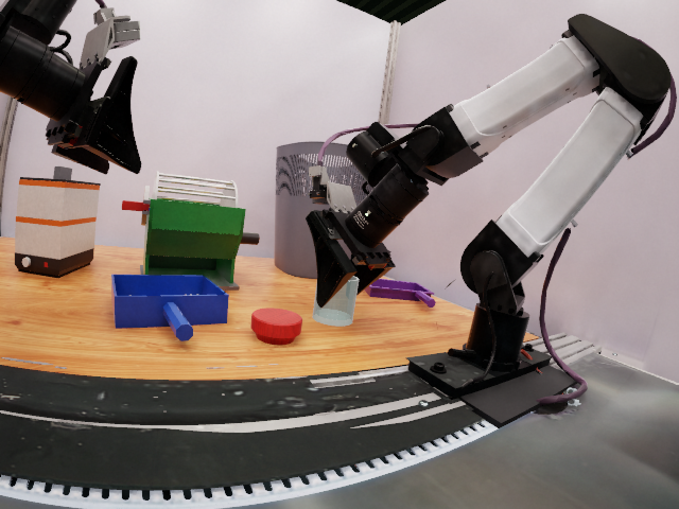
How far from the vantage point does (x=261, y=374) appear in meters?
0.289

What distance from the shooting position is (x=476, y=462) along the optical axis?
0.180 metres

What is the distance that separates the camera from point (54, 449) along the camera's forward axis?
11.4 centimetres

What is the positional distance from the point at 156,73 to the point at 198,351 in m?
0.848

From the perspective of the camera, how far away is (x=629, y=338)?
1.322 ft

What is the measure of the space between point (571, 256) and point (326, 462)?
0.582 meters

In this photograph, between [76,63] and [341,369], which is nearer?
[341,369]

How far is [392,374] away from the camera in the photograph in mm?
318

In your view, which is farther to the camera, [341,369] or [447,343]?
[447,343]

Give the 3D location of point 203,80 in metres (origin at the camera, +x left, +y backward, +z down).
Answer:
(0.395, -0.822, -0.505)

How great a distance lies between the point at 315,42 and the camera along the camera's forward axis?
37.31 inches

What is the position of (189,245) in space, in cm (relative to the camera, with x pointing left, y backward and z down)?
(24.3, -50.4, -1.5)

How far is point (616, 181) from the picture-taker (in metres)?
0.442

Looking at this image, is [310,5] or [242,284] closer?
[242,284]

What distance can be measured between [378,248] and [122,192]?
2.454 ft

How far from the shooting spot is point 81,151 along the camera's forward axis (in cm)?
29.8

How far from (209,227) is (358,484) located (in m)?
0.444
